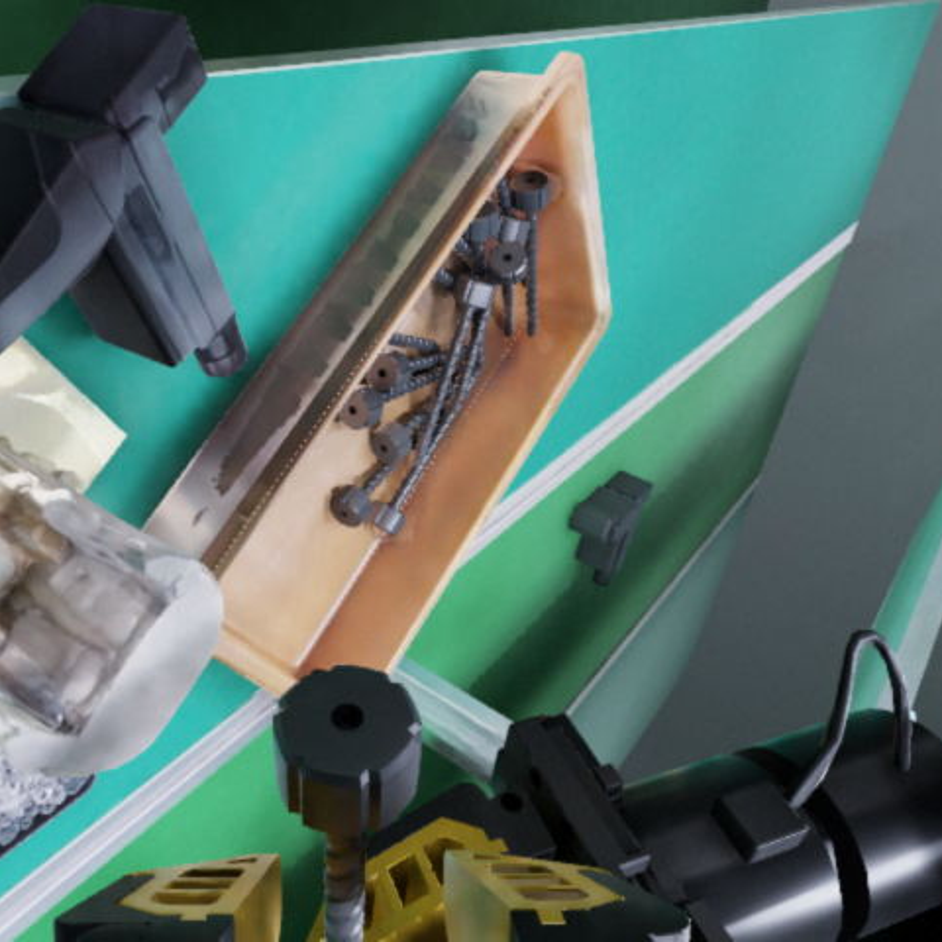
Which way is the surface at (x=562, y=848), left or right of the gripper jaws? Right.
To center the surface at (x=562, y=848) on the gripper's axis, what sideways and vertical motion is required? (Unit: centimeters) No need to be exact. 5 centimeters to the right; 2 centimeters down.
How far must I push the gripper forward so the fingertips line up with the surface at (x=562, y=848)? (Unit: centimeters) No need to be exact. About 5 centimeters.
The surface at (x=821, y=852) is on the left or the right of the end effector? Right.
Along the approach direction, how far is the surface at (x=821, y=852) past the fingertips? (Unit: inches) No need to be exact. About 2 inches.
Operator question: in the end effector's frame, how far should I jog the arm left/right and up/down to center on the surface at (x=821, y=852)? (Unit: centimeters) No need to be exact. 12 centimeters to the right; 2 centimeters down.
